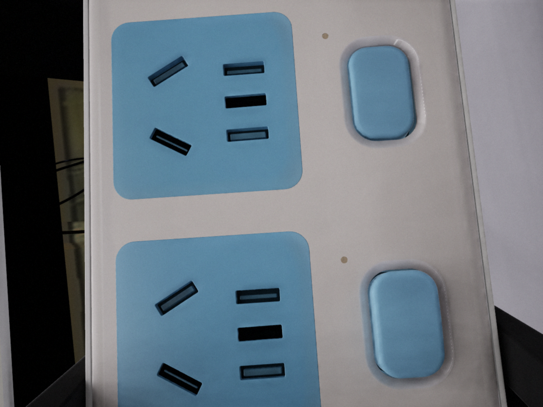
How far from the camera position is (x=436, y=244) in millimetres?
98

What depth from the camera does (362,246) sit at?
98 mm

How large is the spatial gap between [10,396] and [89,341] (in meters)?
1.48

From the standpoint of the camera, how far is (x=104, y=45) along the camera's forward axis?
106mm

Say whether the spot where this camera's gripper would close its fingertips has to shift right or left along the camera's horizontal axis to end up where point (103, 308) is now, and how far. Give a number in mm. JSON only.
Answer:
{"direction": "left", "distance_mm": 34}

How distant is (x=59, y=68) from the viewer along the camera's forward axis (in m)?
1.53

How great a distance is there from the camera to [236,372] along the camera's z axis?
0.10 metres

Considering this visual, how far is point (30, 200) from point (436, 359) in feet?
4.93

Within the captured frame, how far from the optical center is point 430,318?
0.09 meters

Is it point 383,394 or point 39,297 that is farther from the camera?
point 39,297

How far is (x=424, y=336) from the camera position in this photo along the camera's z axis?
91 millimetres

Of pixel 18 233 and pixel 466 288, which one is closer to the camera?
pixel 466 288

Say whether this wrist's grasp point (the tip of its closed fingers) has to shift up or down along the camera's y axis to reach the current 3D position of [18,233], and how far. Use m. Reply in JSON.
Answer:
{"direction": "down", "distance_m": 0.046}

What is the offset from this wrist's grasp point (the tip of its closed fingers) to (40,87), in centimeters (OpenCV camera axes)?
(-65.7, -35.8, 146.4)

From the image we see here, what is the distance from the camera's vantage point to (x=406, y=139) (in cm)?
10.1

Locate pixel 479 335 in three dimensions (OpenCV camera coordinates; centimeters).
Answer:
(3.5, 2.2, 9.5)

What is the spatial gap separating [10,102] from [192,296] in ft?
5.30

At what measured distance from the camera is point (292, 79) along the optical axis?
10.3cm

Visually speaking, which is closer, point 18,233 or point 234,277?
point 234,277

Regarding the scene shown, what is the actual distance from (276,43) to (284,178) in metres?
0.03

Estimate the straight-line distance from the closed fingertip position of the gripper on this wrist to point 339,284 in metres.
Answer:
0.03

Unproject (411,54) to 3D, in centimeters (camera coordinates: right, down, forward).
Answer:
(2.6, -2.8, 10.4)

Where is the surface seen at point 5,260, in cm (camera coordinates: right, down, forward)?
(-65.0, 14.0, 136.7)

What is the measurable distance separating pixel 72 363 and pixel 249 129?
1.38 meters

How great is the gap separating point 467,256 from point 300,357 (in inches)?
1.33
